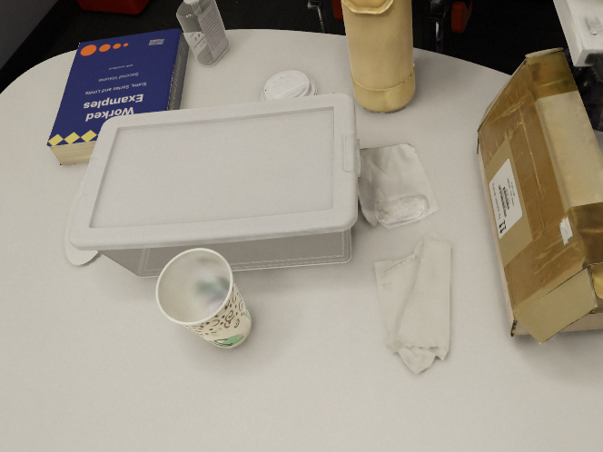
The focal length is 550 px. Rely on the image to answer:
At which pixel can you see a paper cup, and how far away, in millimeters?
[184,291], 641 millimeters

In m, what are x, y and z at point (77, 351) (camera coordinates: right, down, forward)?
(-0.278, 0.157, 0.706)

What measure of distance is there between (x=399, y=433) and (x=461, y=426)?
0.216 ft

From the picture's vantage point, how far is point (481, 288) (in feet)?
2.102

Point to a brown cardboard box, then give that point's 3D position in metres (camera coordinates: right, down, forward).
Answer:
(553,288), at (0.230, 0.057, 0.489)

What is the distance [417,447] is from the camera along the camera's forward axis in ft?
1.848

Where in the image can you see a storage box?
(238,155)

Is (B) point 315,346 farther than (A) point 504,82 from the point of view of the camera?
No

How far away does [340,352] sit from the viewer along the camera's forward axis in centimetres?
63.5

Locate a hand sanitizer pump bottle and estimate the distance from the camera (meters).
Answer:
(205, 14), 0.886 meters

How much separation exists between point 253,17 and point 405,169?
1676 mm

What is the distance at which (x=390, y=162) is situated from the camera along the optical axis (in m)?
0.761

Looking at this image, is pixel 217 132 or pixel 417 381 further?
pixel 217 132

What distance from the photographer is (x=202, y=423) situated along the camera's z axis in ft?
2.046

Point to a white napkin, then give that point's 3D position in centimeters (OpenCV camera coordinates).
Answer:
(409, 288), at (13.0, 7.5, 65.8)

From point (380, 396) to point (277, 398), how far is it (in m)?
0.116

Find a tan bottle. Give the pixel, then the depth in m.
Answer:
(376, 73), 0.754 m

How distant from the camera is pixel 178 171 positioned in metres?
0.674

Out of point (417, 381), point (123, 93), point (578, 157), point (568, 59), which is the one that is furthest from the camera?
point (123, 93)

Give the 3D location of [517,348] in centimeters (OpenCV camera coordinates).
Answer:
(23.9, 13.5, 59.5)

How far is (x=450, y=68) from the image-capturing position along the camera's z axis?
0.841m

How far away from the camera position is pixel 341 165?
62.4 centimetres

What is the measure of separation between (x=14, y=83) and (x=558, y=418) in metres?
1.027
